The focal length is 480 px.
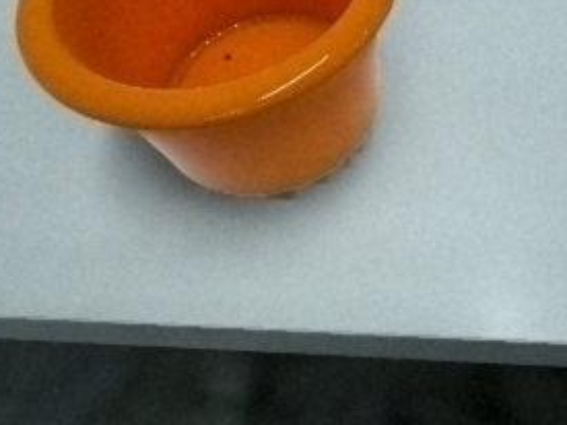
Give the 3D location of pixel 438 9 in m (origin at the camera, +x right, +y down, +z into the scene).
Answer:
(0.034, -0.045, 0.095)

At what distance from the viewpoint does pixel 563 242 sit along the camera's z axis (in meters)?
0.07

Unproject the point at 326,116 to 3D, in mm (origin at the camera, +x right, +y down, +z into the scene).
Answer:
(7, -14, 68)

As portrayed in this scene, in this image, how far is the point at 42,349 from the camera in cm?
62.2

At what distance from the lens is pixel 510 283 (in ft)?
0.23

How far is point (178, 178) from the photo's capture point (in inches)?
3.71

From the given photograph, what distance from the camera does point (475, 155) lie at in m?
0.08

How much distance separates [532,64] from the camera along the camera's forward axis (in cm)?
8.4

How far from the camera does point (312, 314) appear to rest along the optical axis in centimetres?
7.8

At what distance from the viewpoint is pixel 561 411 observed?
57.2 cm

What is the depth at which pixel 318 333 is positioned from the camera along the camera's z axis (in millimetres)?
78
